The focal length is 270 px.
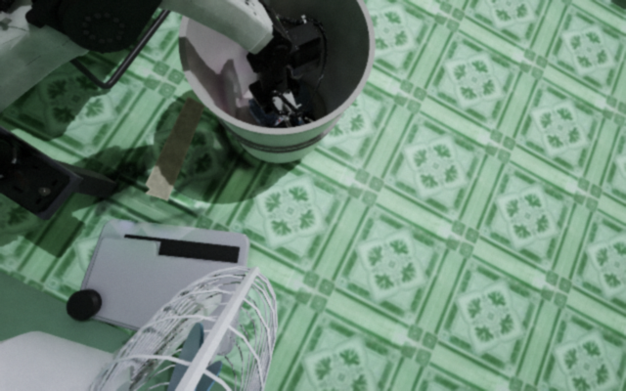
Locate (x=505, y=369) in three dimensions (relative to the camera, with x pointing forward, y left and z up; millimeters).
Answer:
(710, -507, -461)

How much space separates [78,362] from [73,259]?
0.589 meters

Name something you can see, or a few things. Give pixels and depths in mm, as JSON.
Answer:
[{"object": "white appliance", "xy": [193, 272], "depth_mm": 611}]

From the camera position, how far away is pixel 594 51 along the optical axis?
0.876m

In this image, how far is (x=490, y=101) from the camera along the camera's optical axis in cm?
81.0

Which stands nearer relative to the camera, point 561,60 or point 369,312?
point 369,312

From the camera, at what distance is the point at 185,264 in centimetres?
61.1

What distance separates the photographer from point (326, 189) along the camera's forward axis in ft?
2.367

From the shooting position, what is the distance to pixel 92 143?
0.672m

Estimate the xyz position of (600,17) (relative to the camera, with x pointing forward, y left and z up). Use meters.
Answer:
(0.896, -0.956, 0.595)

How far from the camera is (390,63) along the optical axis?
2.595ft

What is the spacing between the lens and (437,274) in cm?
72.4

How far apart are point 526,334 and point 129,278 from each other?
1.012m

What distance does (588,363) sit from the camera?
73.7 cm

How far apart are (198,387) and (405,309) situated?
55.8 cm

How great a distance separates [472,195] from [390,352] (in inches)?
18.91

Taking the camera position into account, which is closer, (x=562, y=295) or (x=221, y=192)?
(x=221, y=192)

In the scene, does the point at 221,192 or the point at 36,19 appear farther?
the point at 221,192
